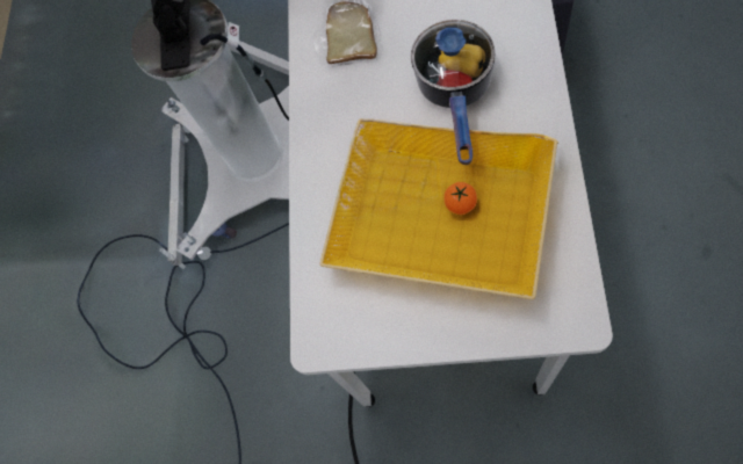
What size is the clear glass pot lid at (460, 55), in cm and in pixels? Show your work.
True span ~ 17.0 cm
Endpoints: (410, 55), (494, 55)
Apparent span = 494 - 410 = 84 px
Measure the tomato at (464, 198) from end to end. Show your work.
True span ~ 6.5 cm
Endpoints: (443, 198), (477, 198)
Apparent span = 477 - 443 = 34 px
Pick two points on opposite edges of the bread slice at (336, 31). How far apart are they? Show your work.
True span ~ 15.1 cm
Endpoints: (313, 35), (379, 26)
Apparent span = sqrt((379 - 313)**2 + (35 - 26)**2) = 67 px
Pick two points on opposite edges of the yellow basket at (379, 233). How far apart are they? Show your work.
True span ~ 40.9 cm
Endpoints: (339, 186), (546, 218)
Apparent span = sqrt((546 - 339)**2 + (218 - 186)**2) = 209 px
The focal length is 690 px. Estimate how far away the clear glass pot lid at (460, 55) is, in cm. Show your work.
Depth = focal length * true span / apparent span = 690 * 17.0 / 84 = 139.6 cm
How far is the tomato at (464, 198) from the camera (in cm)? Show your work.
Depth = focal length * true span / apparent span = 690 * 6.5 / 34 = 131.9 cm
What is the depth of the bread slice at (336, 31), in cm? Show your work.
Depth = focal length * true span / apparent span = 690 * 15.1 / 67 = 155.5 cm
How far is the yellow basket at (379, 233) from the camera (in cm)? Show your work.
Depth = focal length * true span / apparent span = 690 * 40.9 / 209 = 135.0 cm
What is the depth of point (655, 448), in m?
1.877
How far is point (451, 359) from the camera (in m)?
1.292
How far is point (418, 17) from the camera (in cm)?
158.4
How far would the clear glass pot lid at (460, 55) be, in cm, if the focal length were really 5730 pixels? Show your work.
Depth = focal length * true span / apparent span = 5730 * 17.0 / 84 = 1159.6 cm
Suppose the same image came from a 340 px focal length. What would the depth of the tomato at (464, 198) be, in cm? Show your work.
Depth = focal length * true span / apparent span = 340 * 6.5 / 34 = 65.0 cm
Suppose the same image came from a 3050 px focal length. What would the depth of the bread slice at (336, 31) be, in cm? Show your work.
Depth = focal length * true span / apparent span = 3050 * 15.1 / 67 = 687.4 cm
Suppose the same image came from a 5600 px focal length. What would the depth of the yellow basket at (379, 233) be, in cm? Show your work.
Depth = focal length * true span / apparent span = 5600 * 40.9 / 209 = 1095.9 cm
